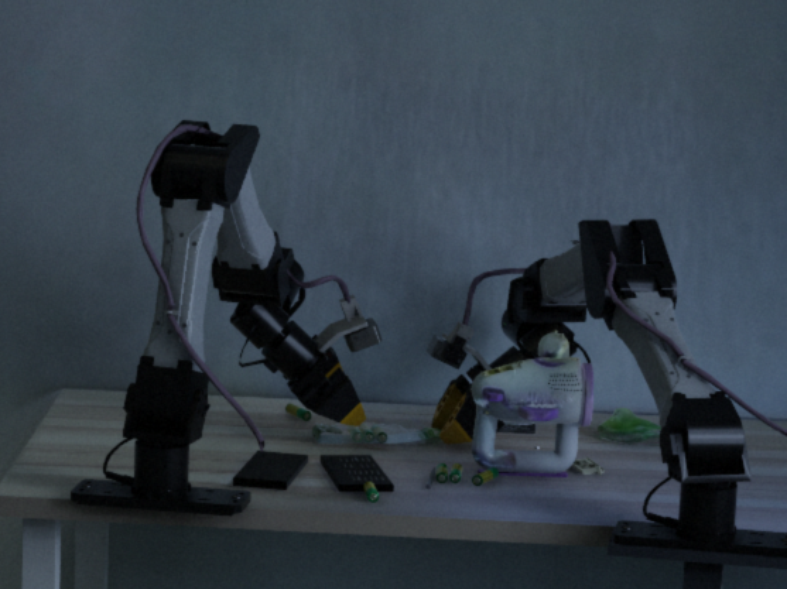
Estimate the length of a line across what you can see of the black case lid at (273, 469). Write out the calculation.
Physical size ≈ 6.9 cm
Endpoints: (241, 467), (299, 472)
Apparent size = √((299 - 241)² + (472 - 467)²) = 58 px
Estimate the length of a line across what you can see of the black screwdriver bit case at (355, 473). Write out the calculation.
Physical size ≈ 6.9 cm
Endpoints: (326, 473), (384, 473)
Apparent size = 384 - 326 = 58 px
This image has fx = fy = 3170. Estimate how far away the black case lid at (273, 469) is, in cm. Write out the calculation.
Depth = focal length × physical size / apparent size = 3170 × 6.9 / 58 = 377.1 cm
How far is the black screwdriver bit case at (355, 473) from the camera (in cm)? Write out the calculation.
Depth = focal length × physical size / apparent size = 3170 × 6.9 / 58 = 377.1 cm
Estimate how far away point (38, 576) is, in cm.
368.1
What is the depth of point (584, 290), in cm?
384.2
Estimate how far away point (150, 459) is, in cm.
359.1
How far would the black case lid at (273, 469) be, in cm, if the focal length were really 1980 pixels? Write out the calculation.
Depth = focal length × physical size / apparent size = 1980 × 6.9 / 58 = 235.6 cm
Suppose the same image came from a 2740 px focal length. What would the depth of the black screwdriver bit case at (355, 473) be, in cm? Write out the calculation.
Depth = focal length × physical size / apparent size = 2740 × 6.9 / 58 = 326.0 cm
